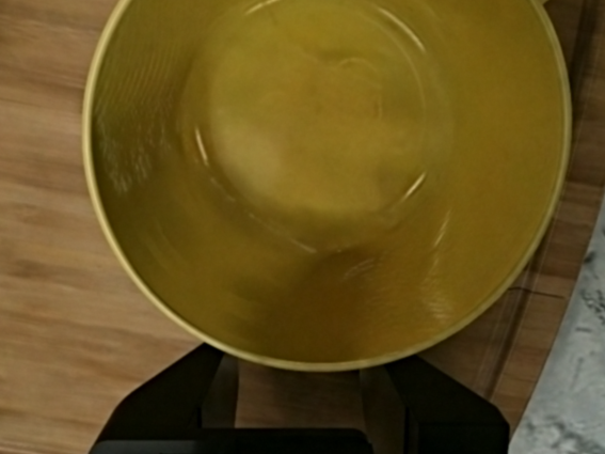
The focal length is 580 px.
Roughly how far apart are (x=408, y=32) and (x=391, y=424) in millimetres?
125

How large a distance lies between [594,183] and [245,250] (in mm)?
131

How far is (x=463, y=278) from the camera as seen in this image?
0.496ft

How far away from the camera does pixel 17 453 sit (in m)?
0.246

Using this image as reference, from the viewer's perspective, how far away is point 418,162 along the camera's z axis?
8.23 inches

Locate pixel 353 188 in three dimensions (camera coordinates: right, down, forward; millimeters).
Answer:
(19, -14, 212)

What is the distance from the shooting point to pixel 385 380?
15.8 centimetres

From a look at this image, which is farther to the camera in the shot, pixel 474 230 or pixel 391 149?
pixel 391 149

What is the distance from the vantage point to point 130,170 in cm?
14.9

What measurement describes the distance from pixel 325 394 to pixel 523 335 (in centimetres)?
8.2

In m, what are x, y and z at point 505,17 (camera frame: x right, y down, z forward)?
(0.046, -0.048, 0.134)

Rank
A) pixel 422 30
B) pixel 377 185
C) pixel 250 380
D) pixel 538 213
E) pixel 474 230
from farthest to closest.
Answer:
pixel 250 380 > pixel 377 185 > pixel 422 30 > pixel 474 230 > pixel 538 213

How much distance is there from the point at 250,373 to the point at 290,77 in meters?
0.117

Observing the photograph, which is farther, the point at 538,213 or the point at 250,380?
the point at 250,380

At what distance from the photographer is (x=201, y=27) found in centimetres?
17.5

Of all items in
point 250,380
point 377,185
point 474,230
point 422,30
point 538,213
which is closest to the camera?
point 538,213

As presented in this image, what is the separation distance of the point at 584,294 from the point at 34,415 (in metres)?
0.236

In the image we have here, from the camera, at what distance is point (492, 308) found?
0.229m

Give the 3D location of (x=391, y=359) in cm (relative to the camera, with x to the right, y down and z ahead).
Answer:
(2.1, 3.2, 14.2)

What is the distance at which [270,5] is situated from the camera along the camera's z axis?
194mm

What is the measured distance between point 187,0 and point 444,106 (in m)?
0.096

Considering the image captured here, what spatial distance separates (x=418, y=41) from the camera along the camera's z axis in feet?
0.641

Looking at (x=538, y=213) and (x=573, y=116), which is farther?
(x=573, y=116)
